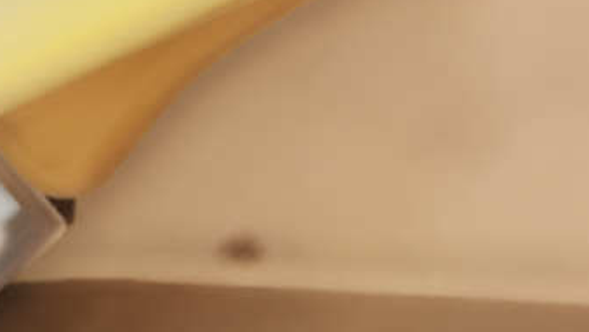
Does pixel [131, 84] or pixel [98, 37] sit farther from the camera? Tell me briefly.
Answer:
Seen from the camera, of pixel [131, 84] and pixel [98, 37] the further one is pixel [131, 84].
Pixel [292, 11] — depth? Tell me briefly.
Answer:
In this image, the depth of pixel [292, 11] is roughly 129 mm.
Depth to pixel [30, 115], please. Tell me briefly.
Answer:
Pixel [30, 115] appears at a camera distance of 116 mm.
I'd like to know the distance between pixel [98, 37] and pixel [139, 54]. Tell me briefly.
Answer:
A string stretched from pixel [98, 37] to pixel [139, 54] would measure 23 mm.
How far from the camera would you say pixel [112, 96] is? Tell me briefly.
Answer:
The depth of pixel [112, 96] is 116 mm.
